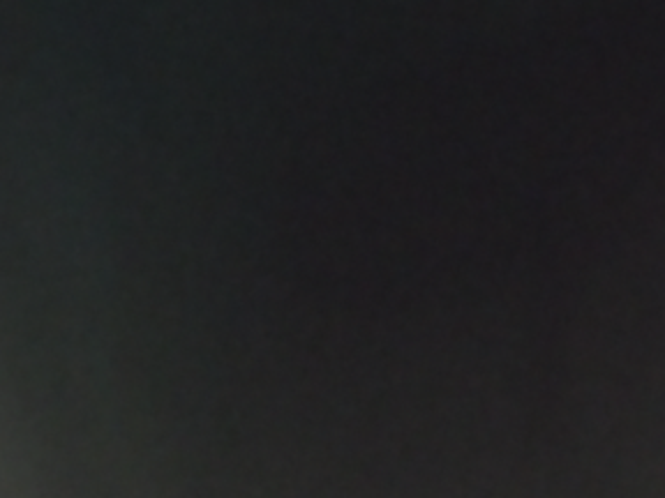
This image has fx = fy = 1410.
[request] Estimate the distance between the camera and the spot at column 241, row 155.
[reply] 121 mm
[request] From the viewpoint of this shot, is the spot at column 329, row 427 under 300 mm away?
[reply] Yes
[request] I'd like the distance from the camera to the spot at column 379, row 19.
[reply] 110 mm
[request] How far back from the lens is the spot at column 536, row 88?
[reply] 116 mm
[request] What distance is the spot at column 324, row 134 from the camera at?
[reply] 119 mm
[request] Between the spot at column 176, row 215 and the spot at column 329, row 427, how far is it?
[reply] 31 mm
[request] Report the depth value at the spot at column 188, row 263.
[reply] 132 mm
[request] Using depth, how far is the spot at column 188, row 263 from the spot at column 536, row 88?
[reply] 37 mm
